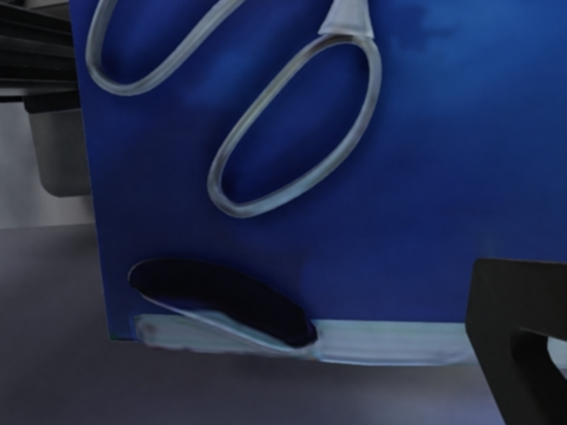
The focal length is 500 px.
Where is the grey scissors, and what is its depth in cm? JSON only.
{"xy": [346, 26], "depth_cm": 18.8}
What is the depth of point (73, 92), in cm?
77.7
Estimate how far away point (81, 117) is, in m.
0.88
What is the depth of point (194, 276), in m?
0.23
